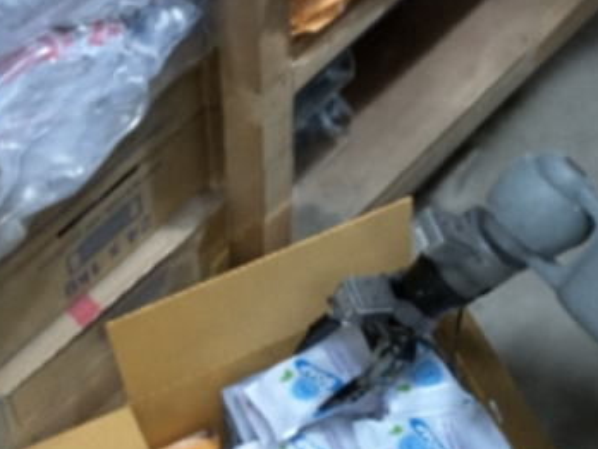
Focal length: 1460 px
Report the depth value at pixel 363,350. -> Approximately 150 cm.
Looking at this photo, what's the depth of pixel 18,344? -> About 138 cm.
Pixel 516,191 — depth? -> I'd estimate 132 cm.
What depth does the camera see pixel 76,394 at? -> The depth is 148 cm.
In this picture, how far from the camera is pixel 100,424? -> Depth: 147 cm.
